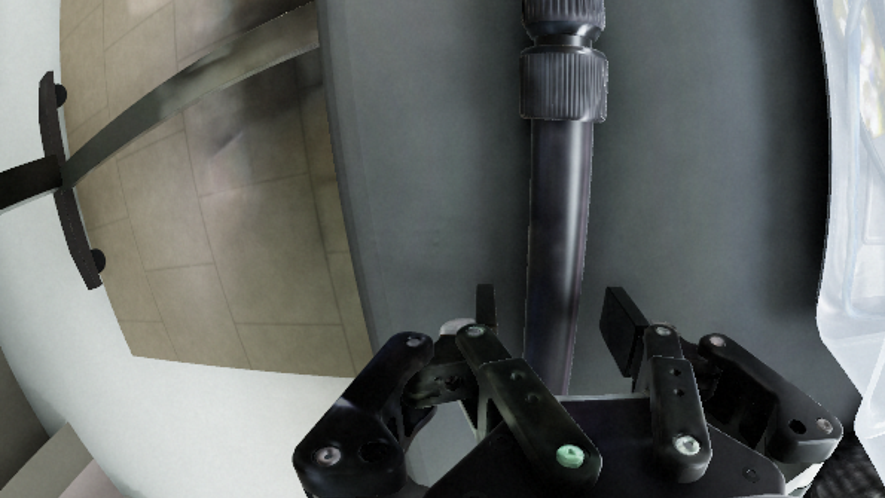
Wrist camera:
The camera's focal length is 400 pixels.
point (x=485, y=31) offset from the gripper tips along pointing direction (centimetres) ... 2.4
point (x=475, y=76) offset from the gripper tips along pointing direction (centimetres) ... 2.4
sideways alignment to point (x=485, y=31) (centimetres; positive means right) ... -2.6
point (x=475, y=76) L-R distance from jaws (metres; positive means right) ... -0.031
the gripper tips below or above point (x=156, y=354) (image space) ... above
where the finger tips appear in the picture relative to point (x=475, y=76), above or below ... below
